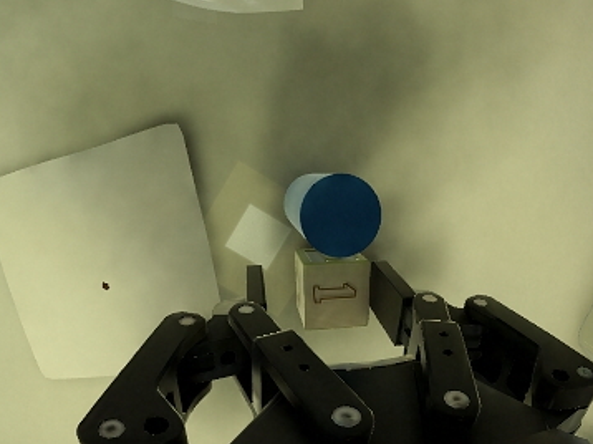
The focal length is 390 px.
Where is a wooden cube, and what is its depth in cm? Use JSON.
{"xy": [318, 294], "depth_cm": 16.1}
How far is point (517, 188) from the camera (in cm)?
18.1
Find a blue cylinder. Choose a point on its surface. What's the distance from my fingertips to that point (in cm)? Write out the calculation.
Where the fingertips would meet: at (315, 282), depth ≈ 17.1 cm
Blue cylinder: at (317, 211), depth ≈ 12.6 cm
Forward = object depth - fingertip depth = 12.6 - 17.1 = -4.5 cm
Right of the fingertips ≈ -0.8 cm
Down from the fingertips ≈ -2.8 cm
Total distance = √(forward² + right² + down²) = √((-4.5)² + (-0.8)² + (-2.8)²) = 5.4 cm
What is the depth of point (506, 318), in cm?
10.4
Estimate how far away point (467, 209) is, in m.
0.184
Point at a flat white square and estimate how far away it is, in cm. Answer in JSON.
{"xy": [120, 269], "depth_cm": 19.0}
